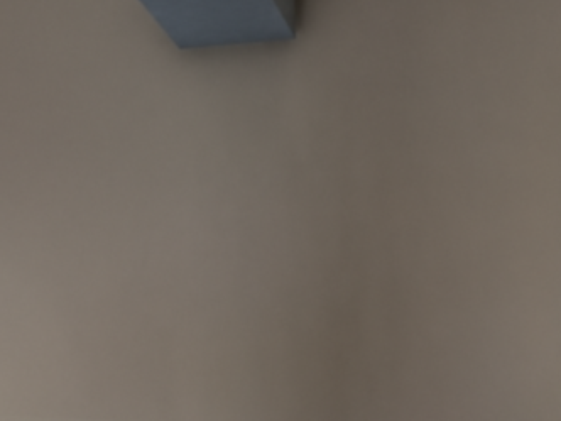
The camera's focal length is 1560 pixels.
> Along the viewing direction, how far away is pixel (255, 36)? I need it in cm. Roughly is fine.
66 centimetres.
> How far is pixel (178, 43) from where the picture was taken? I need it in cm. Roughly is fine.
67 centimetres.
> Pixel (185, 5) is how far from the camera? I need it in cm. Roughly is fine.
63 centimetres.
